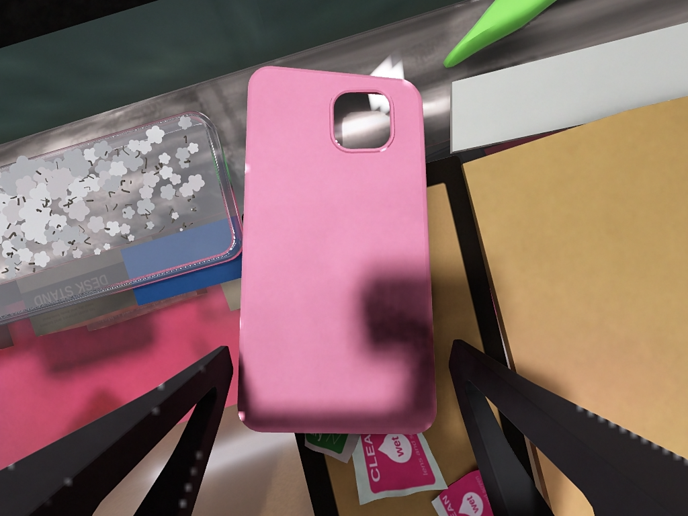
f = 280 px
the depth at the pink phone case near (364,316), in centimeters? Digits only.
11.5
Quick one: depth of the clear floral phone case near (152,191), in centimeters? Digits only.
12.1
How far away from the viewer does pixel (648,76) sit, in centimeters? Digits only.
13.5
Please determine how far apart pixel (4,173) and pixel (648,76) are. In centimeters, please. Digits only.
29.8
Quick check: how far is the pink phone case near (364,316) from the clear floral phone case near (152,191), in centimeters? Digits only.
10.6
What distance separates pixel (398,510) from the camera, in centimeters? Digits only.
12.6
